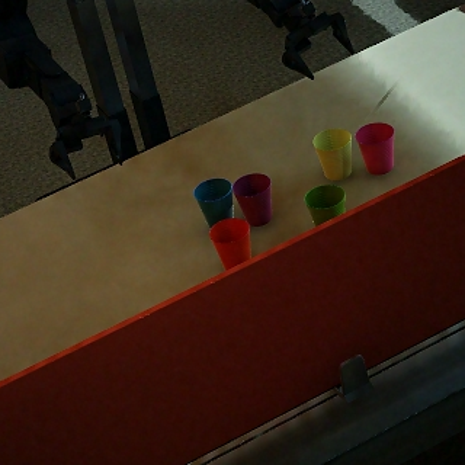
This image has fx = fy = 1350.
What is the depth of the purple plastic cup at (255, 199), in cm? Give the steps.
True size ~ 6.7 cm
Opposite edges: (236, 199), (271, 199)
Size in pixels = 271 - 236 = 35 px
Distance from the camera = focal length * true size / size in pixels = 1350 * 6.7 / 35 = 258.4 cm
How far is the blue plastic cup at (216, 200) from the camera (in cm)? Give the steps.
True size ~ 6.7 cm
Opposite edges: (200, 208), (232, 193)
Size in pixels = sqrt((232 - 200)**2 + (208 - 193)**2) = 35 px
Distance from the camera = focal length * true size / size in pixels = 1350 * 6.7 / 35 = 258.4 cm
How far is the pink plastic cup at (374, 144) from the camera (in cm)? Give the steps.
True size ~ 10.0 cm
Opposite edges: (374, 123), (374, 174)
Size in pixels = 174 - 123 = 51 px
Distance from the camera = focal length * true size / size in pixels = 1350 * 10.0 / 51 = 264.7 cm
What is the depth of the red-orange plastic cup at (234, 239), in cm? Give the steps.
True size ~ 7.0 cm
Opposite edges: (215, 249), (249, 233)
Size in pixels = sqrt((249 - 215)**2 + (249 - 233)**2) = 38 px
Distance from the camera = focal length * true size / size in pixels = 1350 * 7.0 / 38 = 248.7 cm
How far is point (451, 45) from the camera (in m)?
2.983
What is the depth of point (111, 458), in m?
1.983
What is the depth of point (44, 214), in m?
2.831
